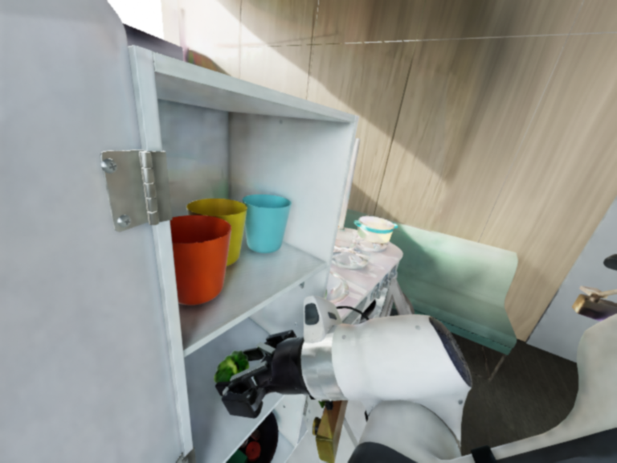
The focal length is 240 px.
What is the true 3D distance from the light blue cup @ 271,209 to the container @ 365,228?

53.5 cm.

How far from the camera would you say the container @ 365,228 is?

81.9 cm.

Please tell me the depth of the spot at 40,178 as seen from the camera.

9.9 cm.

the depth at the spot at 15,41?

8.5 cm.

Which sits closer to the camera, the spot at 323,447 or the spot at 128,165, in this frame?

The spot at 128,165.

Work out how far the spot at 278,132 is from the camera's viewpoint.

39.1 cm.

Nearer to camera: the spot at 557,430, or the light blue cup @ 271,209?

The spot at 557,430.

